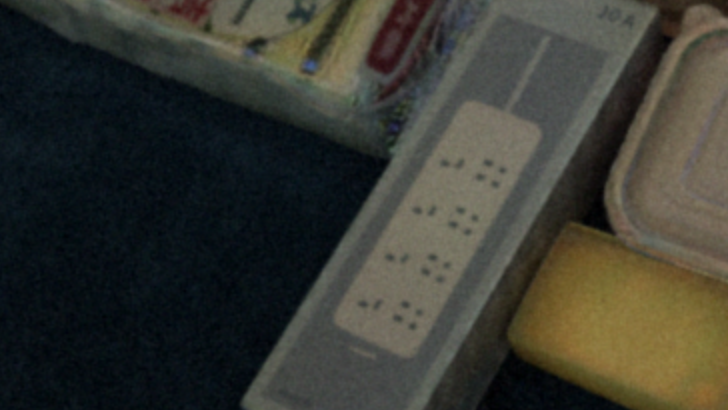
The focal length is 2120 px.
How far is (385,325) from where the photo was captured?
96.0 centimetres

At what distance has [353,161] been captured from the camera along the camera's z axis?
1.074 m

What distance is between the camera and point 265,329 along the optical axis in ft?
3.431

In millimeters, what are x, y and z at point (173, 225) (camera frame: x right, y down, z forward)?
(-97, 10, 1081)

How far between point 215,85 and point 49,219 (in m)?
0.110

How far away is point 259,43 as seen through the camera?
3.394ft

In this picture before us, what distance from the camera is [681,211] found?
37.72 inches

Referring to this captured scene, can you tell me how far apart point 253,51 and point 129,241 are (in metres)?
0.124

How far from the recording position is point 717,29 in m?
0.991

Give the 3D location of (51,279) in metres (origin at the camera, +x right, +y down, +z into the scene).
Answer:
(-0.158, 0.037, 1.084)

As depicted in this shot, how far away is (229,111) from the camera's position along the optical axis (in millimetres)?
1103

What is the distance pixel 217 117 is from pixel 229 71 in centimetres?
3.2

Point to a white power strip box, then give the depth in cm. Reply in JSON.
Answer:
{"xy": [445, 207], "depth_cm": 97.8}

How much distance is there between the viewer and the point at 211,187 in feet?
3.563

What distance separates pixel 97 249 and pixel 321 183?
0.119m
